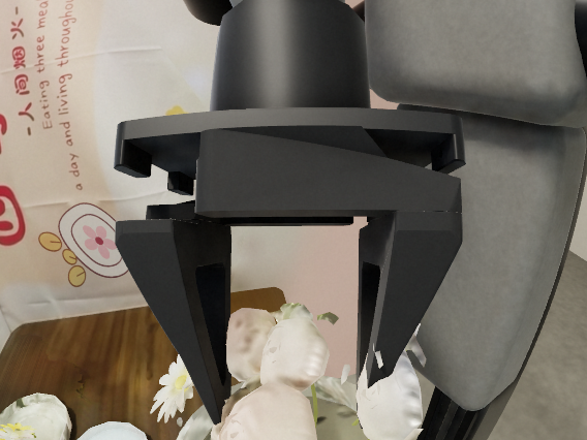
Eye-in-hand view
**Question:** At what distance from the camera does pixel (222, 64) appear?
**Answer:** ~10 cm.

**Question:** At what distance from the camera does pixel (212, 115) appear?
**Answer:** ~9 cm.

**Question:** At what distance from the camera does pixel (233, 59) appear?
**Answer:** ~10 cm.

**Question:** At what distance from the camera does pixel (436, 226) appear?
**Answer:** ~8 cm.

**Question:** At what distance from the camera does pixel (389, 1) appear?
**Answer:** ~24 cm.

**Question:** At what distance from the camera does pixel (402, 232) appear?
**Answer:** ~8 cm.

